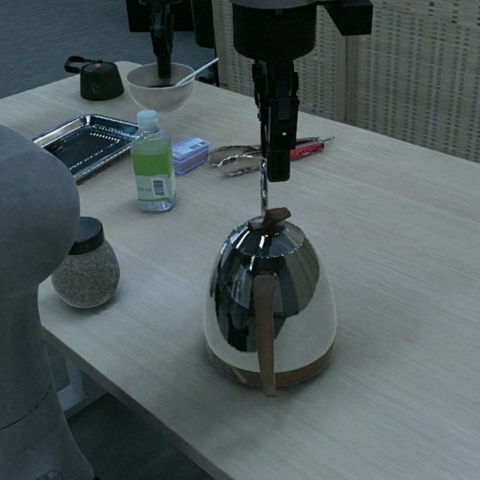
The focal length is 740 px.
the silver kettle @ <271, 318> camera distance: 0.721 meters
required jaw opening for the clear bottle @ <159, 189>: 0.063 meters
farther item, the clear bottle @ <159, 189> vs the silver kettle lid @ <275, 233>: The clear bottle
the dark pot @ <106, 84> compared to the glass jar @ <96, 281>, nearer: The glass jar
